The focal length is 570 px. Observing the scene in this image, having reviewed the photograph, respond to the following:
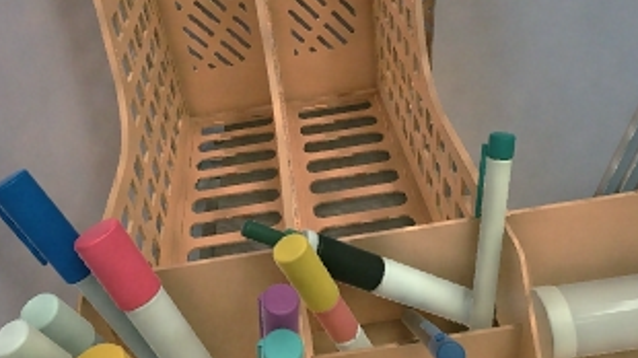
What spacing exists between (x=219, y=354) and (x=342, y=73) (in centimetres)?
27.2

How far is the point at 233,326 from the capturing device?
23.9cm

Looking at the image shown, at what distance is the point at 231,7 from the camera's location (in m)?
0.416

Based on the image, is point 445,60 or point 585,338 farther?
point 445,60

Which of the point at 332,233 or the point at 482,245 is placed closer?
the point at 482,245

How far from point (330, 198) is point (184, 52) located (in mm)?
168

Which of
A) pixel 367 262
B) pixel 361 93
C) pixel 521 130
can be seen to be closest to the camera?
pixel 367 262

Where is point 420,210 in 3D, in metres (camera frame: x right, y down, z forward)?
(0.062, 0.019, 0.348)

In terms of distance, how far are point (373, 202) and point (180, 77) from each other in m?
0.189

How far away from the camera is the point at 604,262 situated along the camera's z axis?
240 mm

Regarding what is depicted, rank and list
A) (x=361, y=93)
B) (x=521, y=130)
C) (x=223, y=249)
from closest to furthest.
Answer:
(x=521, y=130) → (x=223, y=249) → (x=361, y=93)

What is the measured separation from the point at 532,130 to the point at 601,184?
62 mm

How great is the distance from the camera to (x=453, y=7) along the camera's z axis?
0.382 m

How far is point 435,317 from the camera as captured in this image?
9.68 inches

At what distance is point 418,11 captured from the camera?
0.294m

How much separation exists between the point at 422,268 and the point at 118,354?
0.121m

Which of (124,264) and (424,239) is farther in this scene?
(424,239)

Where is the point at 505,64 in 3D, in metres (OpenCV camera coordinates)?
(0.100, -0.061, 0.307)

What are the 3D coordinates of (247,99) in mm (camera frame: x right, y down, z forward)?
(-58, -65, 463)

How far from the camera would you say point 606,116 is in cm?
22.4

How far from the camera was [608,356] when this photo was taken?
0.239 m

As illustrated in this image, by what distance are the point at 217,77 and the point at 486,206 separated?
29.2 centimetres

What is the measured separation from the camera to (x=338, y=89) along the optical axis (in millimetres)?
466
